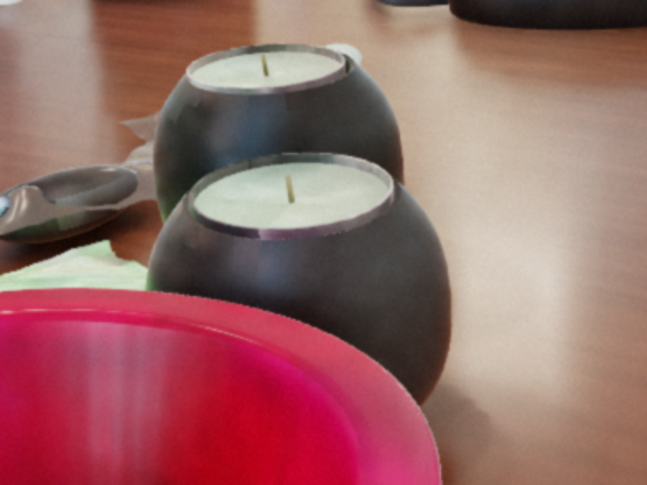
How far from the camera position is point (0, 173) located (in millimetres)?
497

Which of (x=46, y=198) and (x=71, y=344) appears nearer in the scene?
(x=71, y=344)

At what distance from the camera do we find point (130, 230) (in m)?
0.440

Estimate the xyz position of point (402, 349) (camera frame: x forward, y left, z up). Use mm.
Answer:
(293, -16, -21)

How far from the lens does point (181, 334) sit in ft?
0.888

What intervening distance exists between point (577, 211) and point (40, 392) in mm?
197

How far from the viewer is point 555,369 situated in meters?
0.341

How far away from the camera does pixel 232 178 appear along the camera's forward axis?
318 millimetres

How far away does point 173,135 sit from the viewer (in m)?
0.366

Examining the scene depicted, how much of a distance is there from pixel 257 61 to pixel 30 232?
0.293 ft

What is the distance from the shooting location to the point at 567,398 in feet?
1.078

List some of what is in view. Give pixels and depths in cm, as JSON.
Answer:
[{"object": "transparent wrapper", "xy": [55, 217], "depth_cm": 42.4}, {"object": "candle", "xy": [300, 74], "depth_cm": 37.3}]

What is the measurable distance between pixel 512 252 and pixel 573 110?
4.75 inches

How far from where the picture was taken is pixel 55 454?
0.280 meters

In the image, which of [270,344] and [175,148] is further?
[175,148]

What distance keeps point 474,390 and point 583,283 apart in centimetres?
6.2

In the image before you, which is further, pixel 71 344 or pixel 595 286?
pixel 595 286

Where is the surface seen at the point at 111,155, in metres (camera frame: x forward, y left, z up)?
(0.505, 0.072, 0.030)
